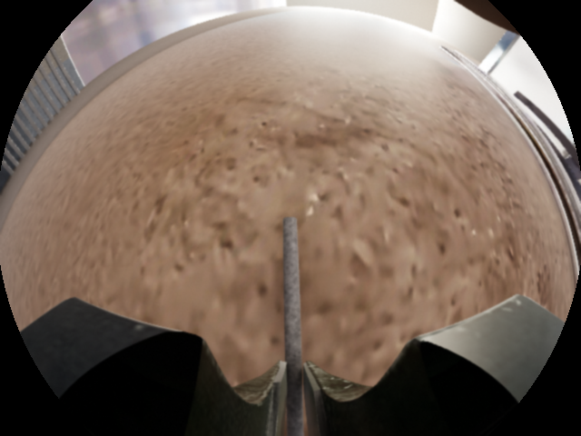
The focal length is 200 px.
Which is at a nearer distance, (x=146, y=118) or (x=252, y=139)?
(x=252, y=139)

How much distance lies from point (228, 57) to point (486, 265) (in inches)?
27.92

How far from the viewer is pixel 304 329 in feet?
0.432

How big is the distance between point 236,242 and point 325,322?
96 millimetres

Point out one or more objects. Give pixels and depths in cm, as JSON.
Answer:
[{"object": "thin gray metal rod", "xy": [290, 281], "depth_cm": 12.1}]

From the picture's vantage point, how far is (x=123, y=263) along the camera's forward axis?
0.155 meters

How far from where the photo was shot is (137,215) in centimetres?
18.3

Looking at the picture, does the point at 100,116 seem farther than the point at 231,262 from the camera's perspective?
Yes

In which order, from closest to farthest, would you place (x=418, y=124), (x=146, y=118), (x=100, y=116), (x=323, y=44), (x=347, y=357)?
(x=347, y=357), (x=418, y=124), (x=146, y=118), (x=100, y=116), (x=323, y=44)

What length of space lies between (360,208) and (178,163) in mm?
214

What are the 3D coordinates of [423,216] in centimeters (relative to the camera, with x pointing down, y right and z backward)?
(-0.1, 13.4, -17.4)

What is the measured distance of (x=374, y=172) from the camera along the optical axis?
0.202 meters

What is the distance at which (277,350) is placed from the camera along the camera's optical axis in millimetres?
124

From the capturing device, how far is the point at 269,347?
125 mm

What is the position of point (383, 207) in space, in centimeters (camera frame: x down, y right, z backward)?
(-1.0, 8.9, -18.0)

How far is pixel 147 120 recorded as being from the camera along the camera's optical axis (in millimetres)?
286

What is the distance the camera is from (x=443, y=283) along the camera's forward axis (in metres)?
0.140

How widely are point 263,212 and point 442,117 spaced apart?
0.374 m
